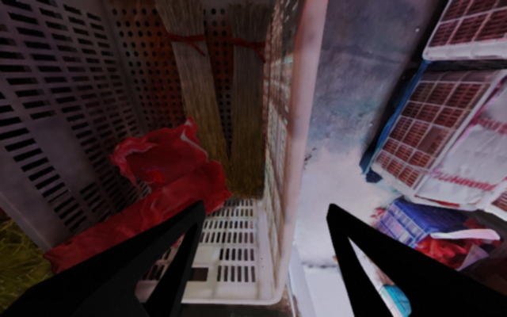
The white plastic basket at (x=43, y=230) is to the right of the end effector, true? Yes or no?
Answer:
no
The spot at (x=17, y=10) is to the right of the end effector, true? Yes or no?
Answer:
no
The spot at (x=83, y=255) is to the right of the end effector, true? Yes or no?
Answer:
no
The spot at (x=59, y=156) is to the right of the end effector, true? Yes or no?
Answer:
no
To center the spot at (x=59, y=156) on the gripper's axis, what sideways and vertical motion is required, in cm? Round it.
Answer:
left 36 cm; down 4 cm
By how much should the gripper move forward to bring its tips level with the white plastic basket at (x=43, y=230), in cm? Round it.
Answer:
8 cm
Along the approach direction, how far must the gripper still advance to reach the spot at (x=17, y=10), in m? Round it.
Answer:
0.20 m
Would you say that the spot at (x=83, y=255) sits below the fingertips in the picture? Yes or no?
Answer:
yes
